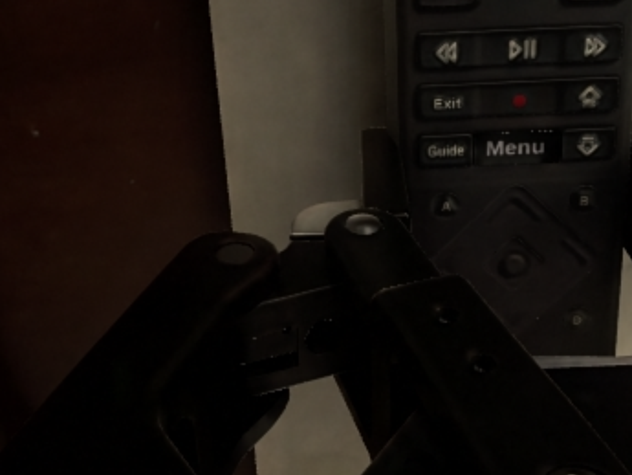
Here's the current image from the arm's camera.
Distance of the point at (242,312) from the lens, in centimeters?
=> 11.1 cm.
Check: the point at (182,123) nearer than 46 cm to camera? Reply YES or NO.
=> YES.
Nearer to camera: the point at (330,169), or the point at (101,362)?
=> The point at (101,362).
Say the depth of the point at (621,376). Give it in centimeters.
=> 9.4 cm.
